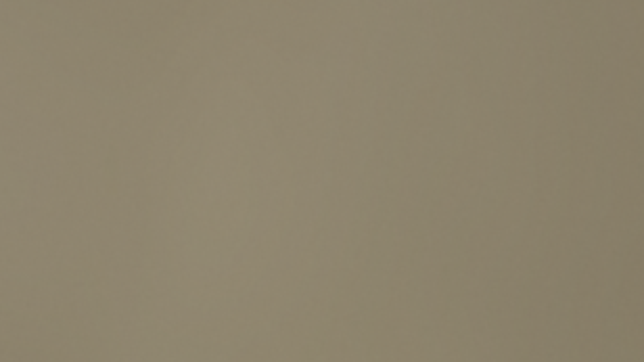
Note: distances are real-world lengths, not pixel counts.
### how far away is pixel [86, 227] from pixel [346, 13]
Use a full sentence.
The distance of pixel [346, 13] from pixel [86, 227] is about 2.6 inches.

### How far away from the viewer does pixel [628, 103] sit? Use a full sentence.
Measured from the camera, pixel [628, 103] is 28.4 inches away.

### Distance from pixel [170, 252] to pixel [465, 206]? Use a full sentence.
In the real scene, pixel [465, 206] and pixel [170, 252] are separated by 2.3 inches, point to point.

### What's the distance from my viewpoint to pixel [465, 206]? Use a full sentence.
Pixel [465, 206] has a depth from the camera of 28.8 inches.

